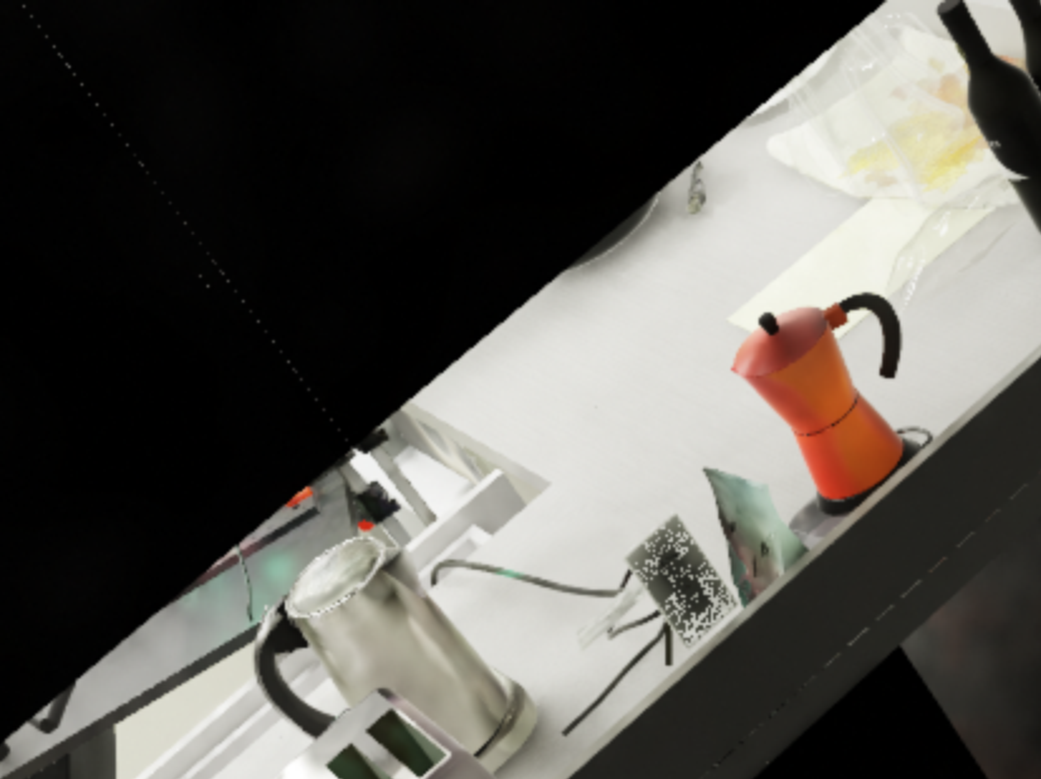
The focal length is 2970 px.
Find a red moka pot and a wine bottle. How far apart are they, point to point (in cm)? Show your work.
Red moka pot: at (805, 349), depth: about 287.3 cm
Wine bottle: at (1037, 150), depth: about 317.1 cm
Offset across the image: about 34.7 cm
Depth offset = 317.1 - 287.3 = 29.8 cm
Distance = sqrt(offset across the image^2 + depth offset^2) = sqrt(34.7^2 + 29.8^2) = 45.7 cm
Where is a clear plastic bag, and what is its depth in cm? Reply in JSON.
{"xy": [966, 223], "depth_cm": 326.5}
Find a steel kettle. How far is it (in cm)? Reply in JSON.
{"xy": [399, 623], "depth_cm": 293.5}
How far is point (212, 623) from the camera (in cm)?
355.0
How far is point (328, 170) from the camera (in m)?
2.494
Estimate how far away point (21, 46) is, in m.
2.352
